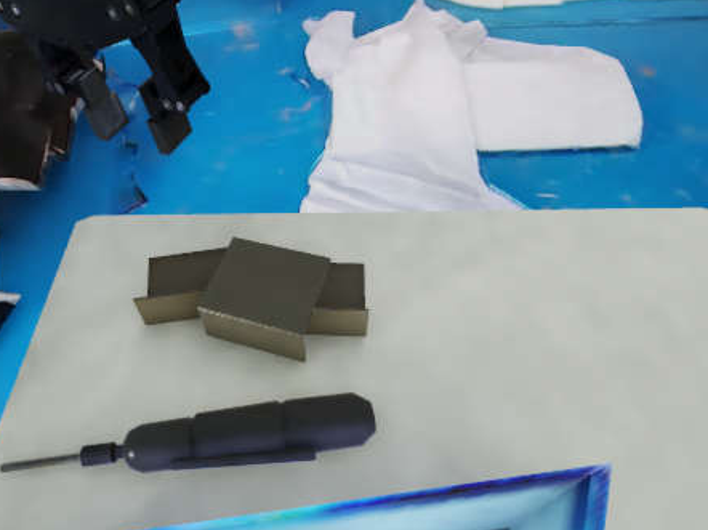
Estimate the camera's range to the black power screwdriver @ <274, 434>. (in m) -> 0.318 meters or so.
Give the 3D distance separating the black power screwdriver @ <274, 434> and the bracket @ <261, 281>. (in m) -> Roughly 0.112 meters in a straight line.
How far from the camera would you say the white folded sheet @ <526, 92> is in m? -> The white folded sheet @ <526, 92> sits about 1.843 meters away.
